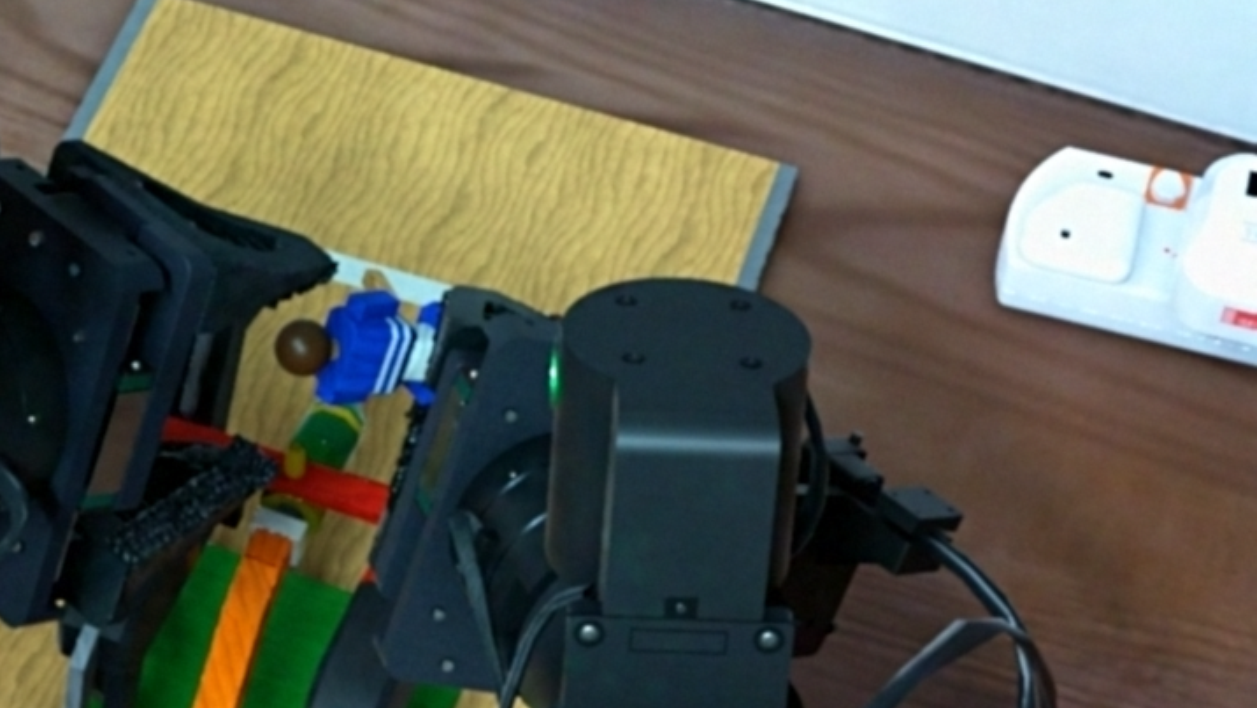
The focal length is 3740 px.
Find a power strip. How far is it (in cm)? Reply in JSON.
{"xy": [1082, 215], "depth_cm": 131.5}
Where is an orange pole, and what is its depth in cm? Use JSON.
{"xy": [269, 538], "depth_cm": 112.7}
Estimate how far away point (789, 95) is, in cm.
139.1
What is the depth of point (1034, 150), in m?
1.378
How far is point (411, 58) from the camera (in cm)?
139.5
